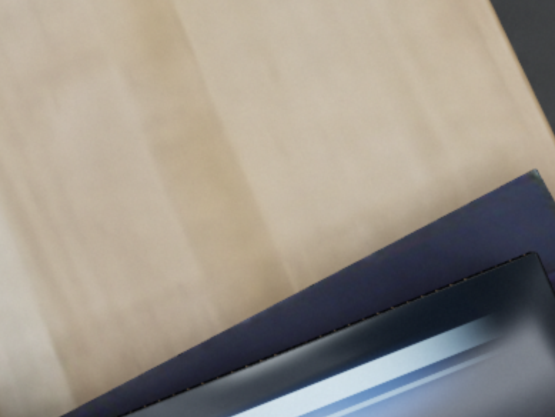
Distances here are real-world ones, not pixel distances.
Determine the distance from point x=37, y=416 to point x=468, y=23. 18.8 cm
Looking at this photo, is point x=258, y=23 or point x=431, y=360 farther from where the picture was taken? point x=258, y=23
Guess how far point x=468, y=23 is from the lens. 39.5 cm
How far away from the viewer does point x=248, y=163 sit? 39.3 cm
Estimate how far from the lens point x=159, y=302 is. 38.7 cm
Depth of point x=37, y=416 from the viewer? 38.3 cm
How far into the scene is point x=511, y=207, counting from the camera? 36.2 cm
